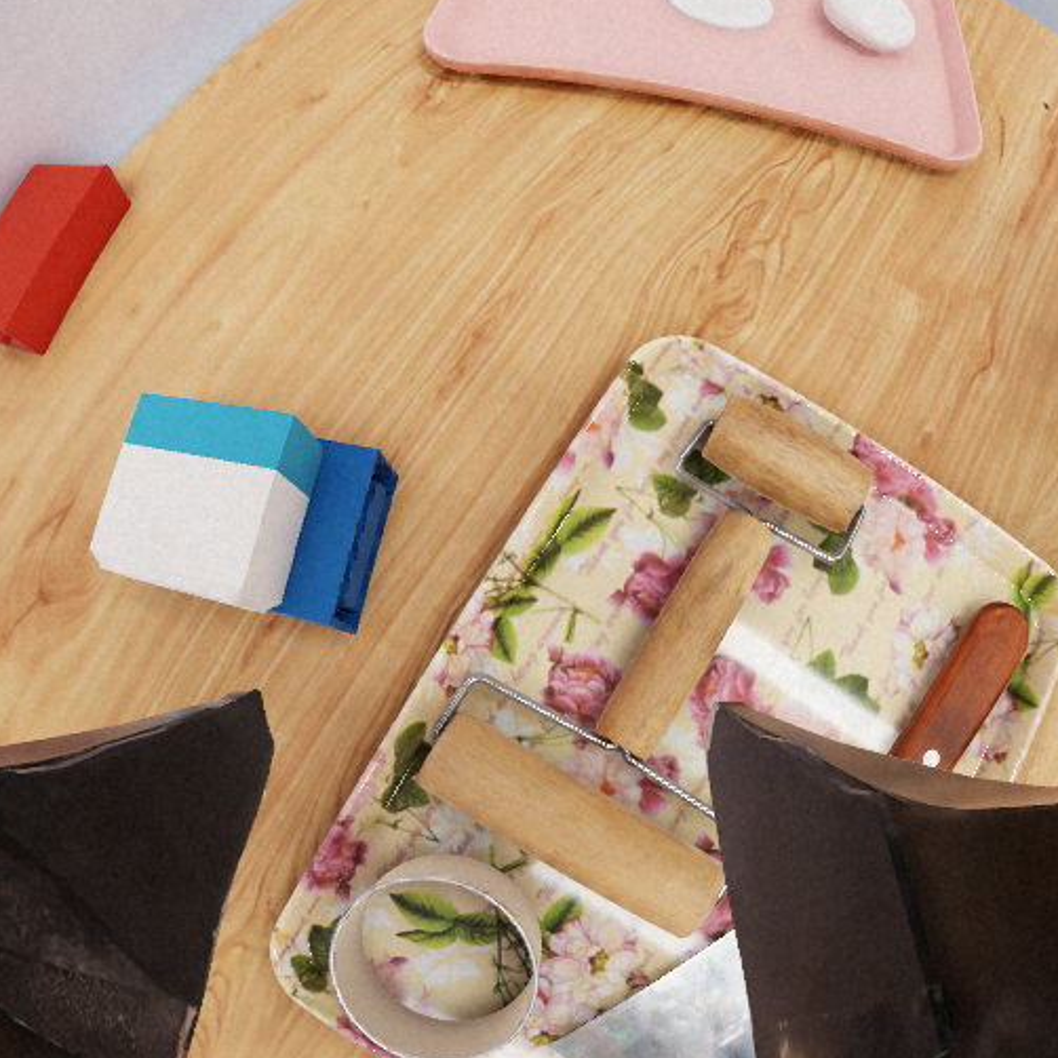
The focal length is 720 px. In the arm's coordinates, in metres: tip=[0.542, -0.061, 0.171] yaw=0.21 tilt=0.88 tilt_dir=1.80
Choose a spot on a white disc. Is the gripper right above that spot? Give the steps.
White disc: pixel (732, 3)
Going straight down, the gripper lands at: (525, 701)
Error right in the picture: about 0.113 m
Error up in the picture: about 0.386 m
Picture right, in the arm's axes = (cos(yaw), sin(yaw)) = (cos(0.21), sin(0.21)) = (0.978, 0.208)
Picture up, in the arm's axes = (-sin(yaw), cos(yaw)) = (-0.208, 0.978)
Move = error right * picture right + error up * picture up = 0.113 * (0.978, 0.208) + 0.386 * (-0.208, 0.978) = (0.030, 0.401) m
Target = tip + move = (0.542, -0.061) + (0.030, 0.401) = (0.572, 0.340) m
Distance to move = sqrt(0.030^2 + 0.401^2) = 0.402 m
Lined up (within 0.02 m)? 0.402 >= 0.02, so no
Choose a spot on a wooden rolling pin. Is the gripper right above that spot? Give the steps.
Wooden rolling pin: pixel (610, 850)
Going straight down, the gripper lands at: (525, 701)
Error right in the picture: about 0.028 m
Error up in the picture: about -0.049 m
Picture right, in the arm's axes = (cos(yaw), sin(yaw)) = (cos(0.21), sin(0.21)) = (0.978, 0.208)
Picture up, in the arm's axes = (-sin(yaw), cos(yaw)) = (-0.208, 0.978)
Move = error right * picture right + error up * picture up = 0.028 * (0.978, 0.208) + (-0.049) * (-0.208, 0.978) = (0.038, -0.042) m
Target = tip + move = (0.542, -0.061) + (0.038, -0.042) = (0.580, -0.103) m
Distance to move = sqrt(0.038^2 + (-0.042)^2) = 0.057 m
Lined up (within 0.02 m)? 0.057 >= 0.02, so no
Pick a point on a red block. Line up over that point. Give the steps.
Red block: pixel (24, 260)
Going straight down, the gripper lands at: (525, 701)
Error right in the picture: about -0.255 m
Error up in the picture: about 0.204 m
Picture right, in the arm's axes = (cos(yaw), sin(yaw)) = (cos(0.21), sin(0.21)) = (0.978, 0.208)
Picture up, in the arm's axes = (-sin(yaw), cos(yaw)) = (-0.208, 0.978)
Move = error right * picture right + error up * picture up = -0.255 * (0.978, 0.208) + 0.204 * (-0.208, 0.978) = (-0.292, 0.146) m
Target = tip + move = (0.542, -0.061) + (-0.292, 0.146) = (0.250, 0.085) m
Distance to move = sqrt((-0.292)^2 + 0.146^2) = 0.326 m
Lined up before moving (within 0.02 m)? 0.326 >= 0.02, so no
